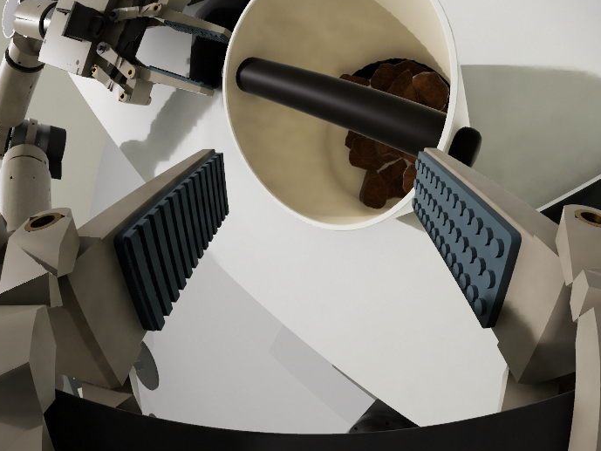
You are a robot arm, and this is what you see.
<question>the surface at (x=385, y=133) or the cream knock box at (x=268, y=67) closer to fingers
Answer in a sentence.</question>
<answer>The surface at (x=385, y=133) — that one's closer.</answer>
<question>the surface at (x=365, y=197) or the surface at (x=423, y=29) closer to fingers
Answer in a sentence.</question>
<answer>The surface at (x=423, y=29) — that one's closer.</answer>
